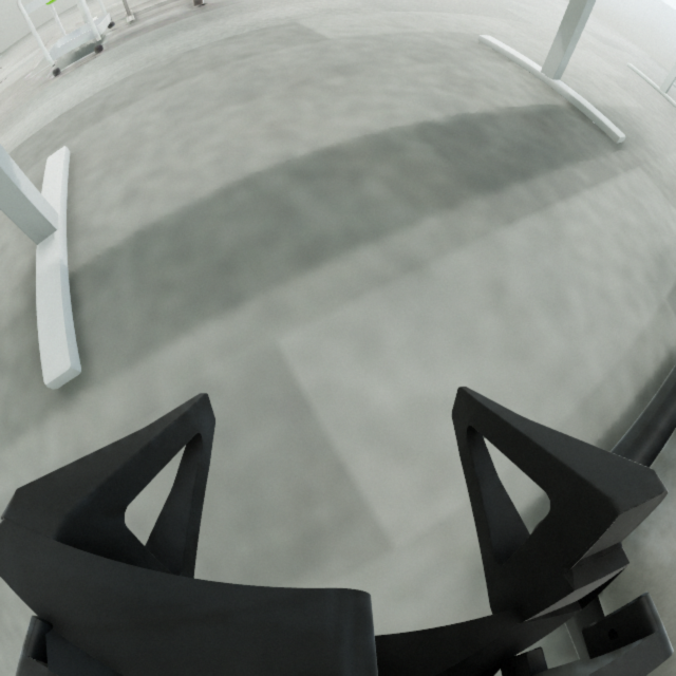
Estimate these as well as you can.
In the direction the gripper is pointing, how far off is the spot at pixel (x=260, y=358)?
(a) 4.7 inches
(b) 27.4 inches
(c) 8.5 inches
(d) 15.2 inches
c
How far are you from the spot at pixel (x=189, y=287)? Measure from the fingertips.
(a) 8.3 inches
(b) 13.5 inches
b
How far must I push the gripper forward so the fingertips line up with the spot at pixel (x=221, y=239)?
(a) 3.0 inches
(b) 4.9 inches
(c) 8.2 inches
(d) 13.5 inches
d
Is the spot at pixel (x=221, y=239) sitting left or right of the fingertips?
(a) left
(b) right
a
Left/right offset of the spot at pixel (x=260, y=358) with respect to the end effector?
(a) right 3.0 inches
(b) left 3.0 inches
b
